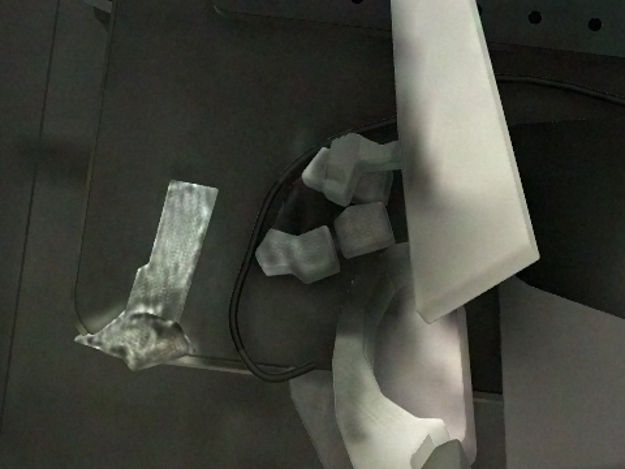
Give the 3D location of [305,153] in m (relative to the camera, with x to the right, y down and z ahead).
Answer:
(-0.003, -0.035, 1.008)

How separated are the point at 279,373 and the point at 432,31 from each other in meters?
0.169

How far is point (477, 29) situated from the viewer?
91.7 centimetres

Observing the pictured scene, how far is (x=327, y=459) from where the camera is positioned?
0.987m

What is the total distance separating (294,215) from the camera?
3.296 ft

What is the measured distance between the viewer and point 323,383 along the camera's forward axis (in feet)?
3.255

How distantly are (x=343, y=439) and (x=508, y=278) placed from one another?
0.109 metres

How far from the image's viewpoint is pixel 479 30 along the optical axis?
919 millimetres

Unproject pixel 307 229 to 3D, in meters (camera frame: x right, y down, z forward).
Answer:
(-0.002, -0.002, 1.003)

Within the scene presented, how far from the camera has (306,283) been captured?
998 mm

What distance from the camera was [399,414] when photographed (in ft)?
3.137

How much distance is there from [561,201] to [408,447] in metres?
0.118

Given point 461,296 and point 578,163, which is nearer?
point 461,296

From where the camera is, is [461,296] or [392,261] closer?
[461,296]

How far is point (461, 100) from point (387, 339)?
0.115 m

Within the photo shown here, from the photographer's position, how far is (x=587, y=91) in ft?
3.287

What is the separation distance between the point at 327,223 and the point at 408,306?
0.056 metres

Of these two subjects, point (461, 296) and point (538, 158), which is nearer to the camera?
point (461, 296)

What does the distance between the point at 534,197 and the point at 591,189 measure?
0.024m

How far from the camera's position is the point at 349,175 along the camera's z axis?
37.47 inches

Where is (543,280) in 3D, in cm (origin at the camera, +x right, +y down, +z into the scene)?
(9.4, 1.9, 95.9)
